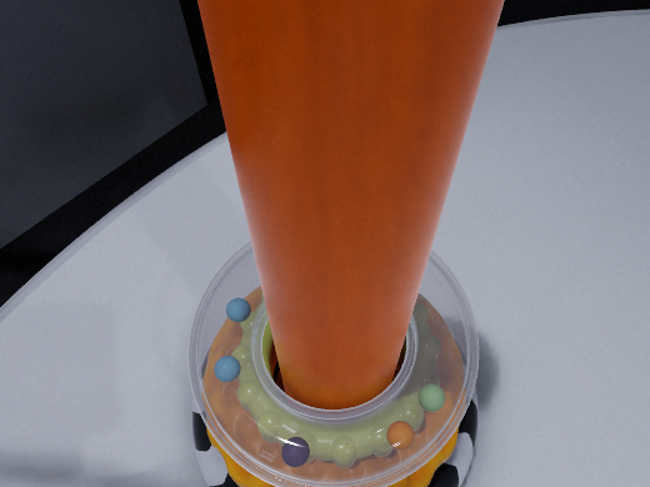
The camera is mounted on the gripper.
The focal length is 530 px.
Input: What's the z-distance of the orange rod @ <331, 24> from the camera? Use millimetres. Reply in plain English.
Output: The orange rod @ <331, 24> sits 53 mm from the camera.
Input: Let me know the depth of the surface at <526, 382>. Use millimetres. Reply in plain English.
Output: The camera is separated from the surface at <526, 382> by 217 mm.
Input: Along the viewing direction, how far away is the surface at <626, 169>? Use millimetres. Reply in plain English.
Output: Seen from the camera, the surface at <626, 169> lies at a depth of 282 mm.
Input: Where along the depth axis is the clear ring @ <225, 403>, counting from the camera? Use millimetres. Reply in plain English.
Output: Looking through the camera, the clear ring @ <225, 403> is about 138 mm away.
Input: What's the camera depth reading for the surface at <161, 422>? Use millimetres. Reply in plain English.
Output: Looking through the camera, the surface at <161, 422> is about 217 mm away.
